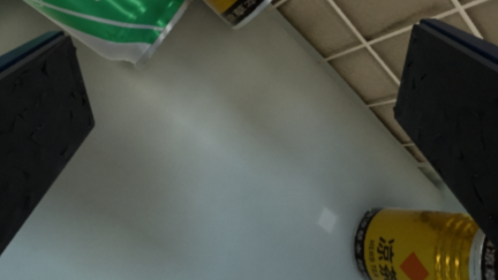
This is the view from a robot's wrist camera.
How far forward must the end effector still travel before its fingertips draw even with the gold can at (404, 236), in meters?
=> Ignoring sideways offset, the gold can at (404, 236) is ahead of the fingertips along the gripper's axis by 0.092 m.
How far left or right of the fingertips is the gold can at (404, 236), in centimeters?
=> The left/right gap between the gripper fingers and the gold can at (404, 236) measures 11.5 cm right.
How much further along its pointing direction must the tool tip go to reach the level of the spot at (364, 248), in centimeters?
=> Looking down the gripper's axis, the fingertips are behind the spot at (364, 248) by 10.4 cm.
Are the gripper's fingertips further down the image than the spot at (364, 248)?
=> No.
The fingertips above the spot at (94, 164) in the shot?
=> Yes.
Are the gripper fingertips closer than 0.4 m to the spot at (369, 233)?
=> yes
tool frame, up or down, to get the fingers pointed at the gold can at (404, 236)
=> In the end effector's frame, pointing straight at the gold can at (404, 236) requires the gripper to move down.
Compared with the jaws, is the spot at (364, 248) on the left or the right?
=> The spot at (364, 248) is positioned to the gripper's right.
